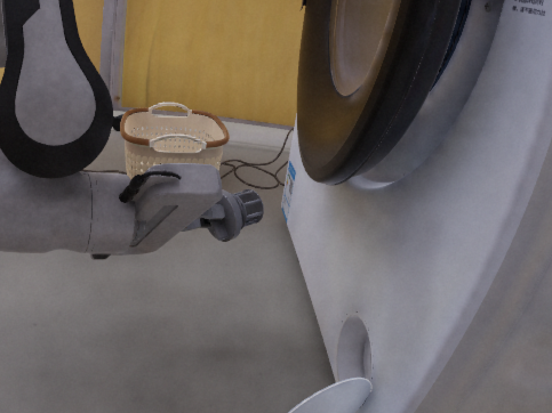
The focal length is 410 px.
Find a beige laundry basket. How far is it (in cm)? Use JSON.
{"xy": [207, 150], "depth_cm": 80.1}
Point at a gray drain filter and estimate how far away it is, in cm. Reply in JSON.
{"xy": [241, 216], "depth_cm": 50.3}
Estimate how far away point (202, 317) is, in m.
0.57
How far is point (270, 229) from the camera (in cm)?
82.6
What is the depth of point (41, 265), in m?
0.63
